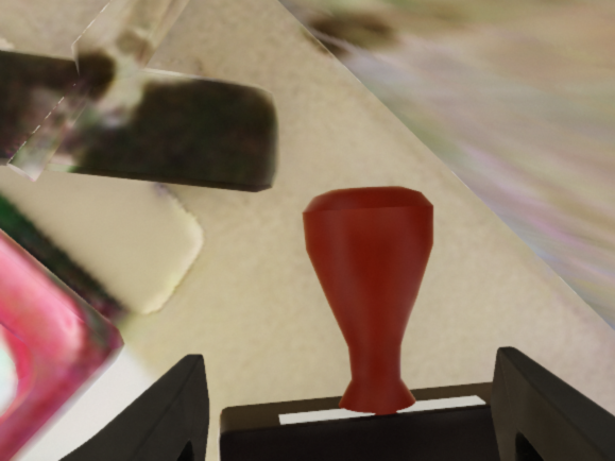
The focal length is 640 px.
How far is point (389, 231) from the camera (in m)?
0.140
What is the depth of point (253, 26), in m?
0.173
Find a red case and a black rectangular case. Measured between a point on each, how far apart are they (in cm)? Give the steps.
Red case: pixel (55, 331), depth ≈ 14.0 cm
Black rectangular case: pixel (164, 131), depth ≈ 15.1 cm
Difference in the image plane ≈ 5.0 cm
Depth difference = 15.1 − 14.0 = 1.1 cm
Total distance = √(difference in the image plane² + depth difference²) = √(5.0² + 1.1²) = 5.1 cm
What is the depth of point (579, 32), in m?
0.090
